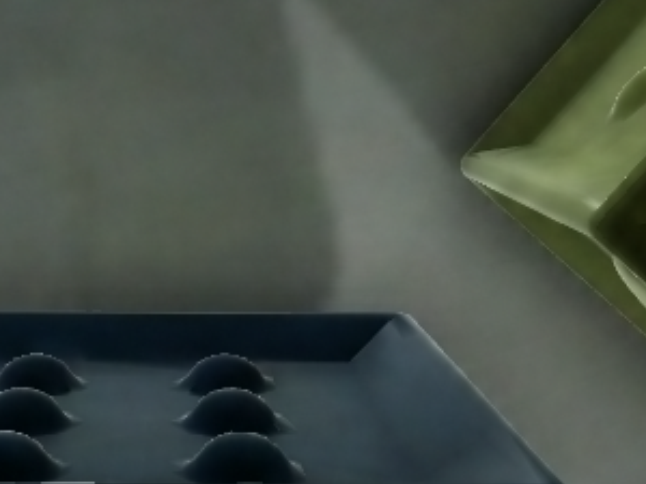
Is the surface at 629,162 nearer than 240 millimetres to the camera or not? Yep.
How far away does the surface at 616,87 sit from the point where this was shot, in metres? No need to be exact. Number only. 0.14
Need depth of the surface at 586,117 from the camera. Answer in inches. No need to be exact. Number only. 6
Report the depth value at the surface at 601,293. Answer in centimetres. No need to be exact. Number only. 16
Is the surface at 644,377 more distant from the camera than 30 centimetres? Nope.
